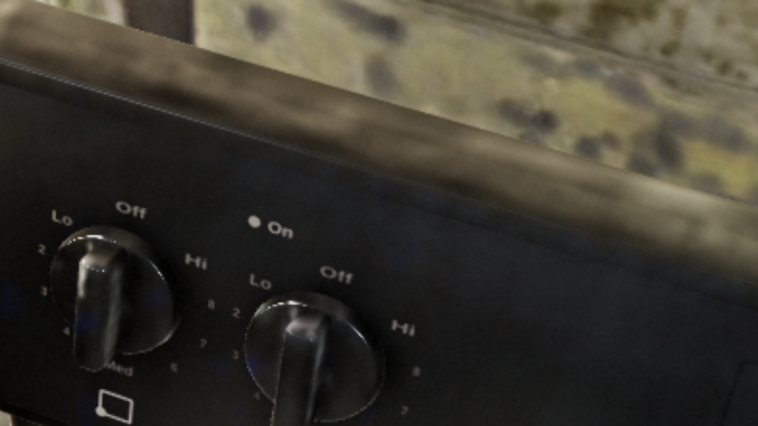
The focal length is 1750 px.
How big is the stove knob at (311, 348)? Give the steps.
Actual size: about 4.7 cm
Edges: (290, 293), (339, 419)
Apparent size = sqrt((339 - 290)^2 + (419 - 293)^2) = 135 px
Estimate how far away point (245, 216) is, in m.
0.561
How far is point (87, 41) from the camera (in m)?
0.567
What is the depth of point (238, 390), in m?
0.600
